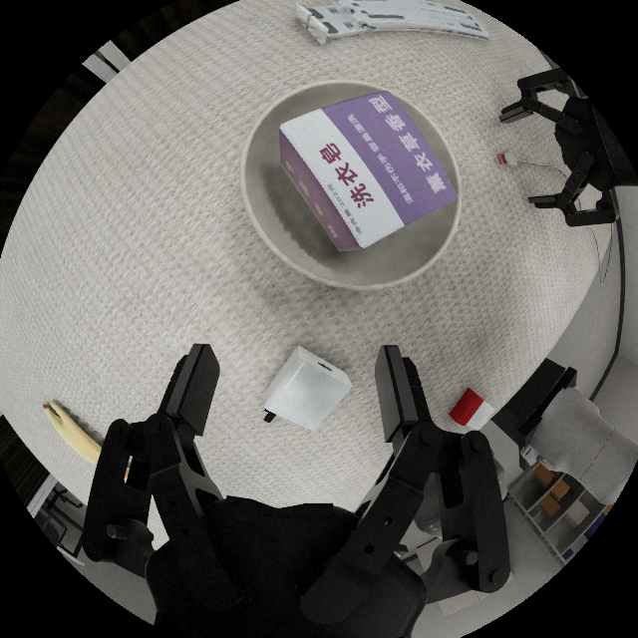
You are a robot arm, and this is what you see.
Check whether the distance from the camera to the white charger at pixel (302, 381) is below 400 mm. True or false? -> true
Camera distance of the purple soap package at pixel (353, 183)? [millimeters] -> Its depth is about 94 mm.
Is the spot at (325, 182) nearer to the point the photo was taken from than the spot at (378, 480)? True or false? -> false
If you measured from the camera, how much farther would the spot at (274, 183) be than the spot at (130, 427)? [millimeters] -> Something like 64 mm.
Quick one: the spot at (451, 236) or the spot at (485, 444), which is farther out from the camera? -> The spot at (451, 236) is the farther one.
